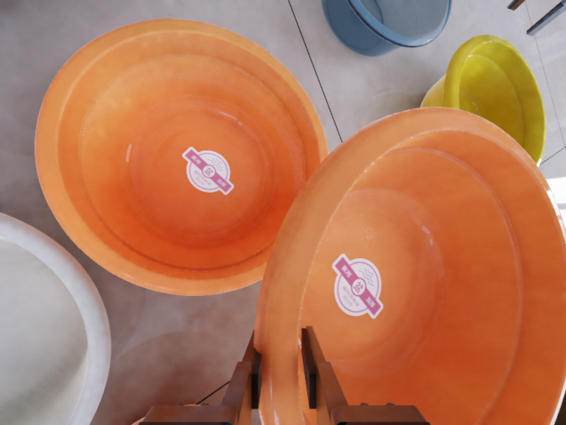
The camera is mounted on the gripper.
Who is nearer to the camera, the point at column 50, row 413 or the point at column 79, row 274?
point at column 79, row 274
How far back from the lens is the orange basin located at column 211, row 187, in metres? No need to be exact. Leave out the unit.
0.37
What's the camera depth reading for the point at column 73, row 175, in metres? No need to be exact. Leave out the unit.
0.24
Could you estimate how far the point at column 557, row 319 is from the camera, in metres? No need to be exact. Leave out the unit.
0.22
What distance is the point at column 250, row 49 from the camera at, in metres? No need to be exact. Leave out the unit.
0.28
How far back from the lens is the point at column 474, row 289, in metres? No need to be exact. Leave out the unit.
0.28
Need depth of the point at column 63, row 401 from the camera. I need it in metres. No need to be exact. Leave out the unit.
0.27
